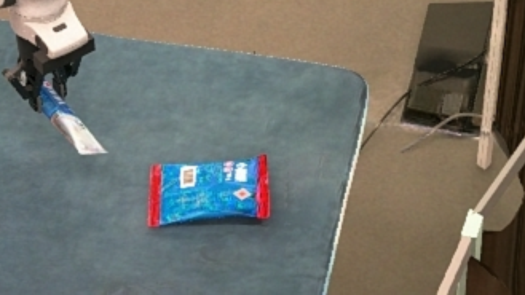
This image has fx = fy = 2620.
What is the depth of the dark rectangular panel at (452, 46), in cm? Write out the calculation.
Real span ≈ 12.3 cm
Edges: (419, 38), (480, 53)
Span in the image = √((480 − 419)² + (53 − 38)²) = 63 px
Distance = focal length × real span / span in the image = 2620 × 12.3 / 63 = 511.5 cm
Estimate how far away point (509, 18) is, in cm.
463.2
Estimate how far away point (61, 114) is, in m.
3.927
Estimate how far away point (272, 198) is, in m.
3.936
